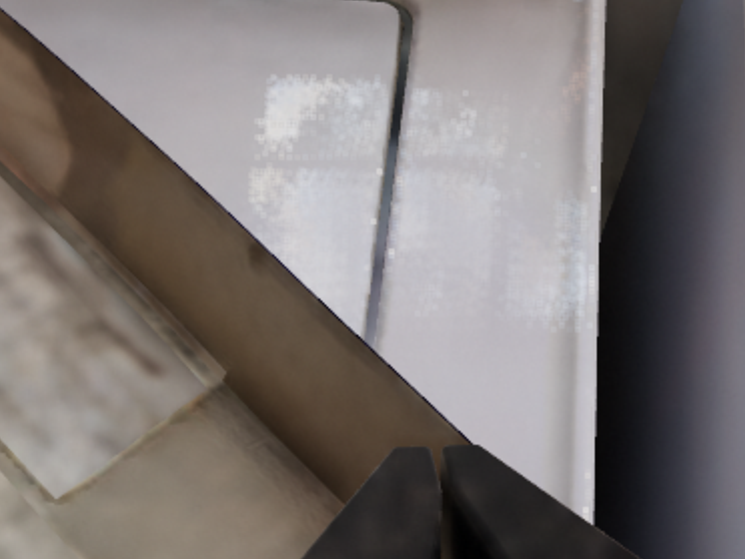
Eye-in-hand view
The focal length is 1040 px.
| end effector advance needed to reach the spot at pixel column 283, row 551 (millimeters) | 54 |
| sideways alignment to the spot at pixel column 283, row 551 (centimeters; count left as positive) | +2.1 |
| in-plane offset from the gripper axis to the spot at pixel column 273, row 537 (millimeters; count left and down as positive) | +23, +42 |
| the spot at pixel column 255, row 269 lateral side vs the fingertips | left |
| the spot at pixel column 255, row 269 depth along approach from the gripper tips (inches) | 3.6 |
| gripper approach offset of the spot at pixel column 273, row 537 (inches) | 2.2 |
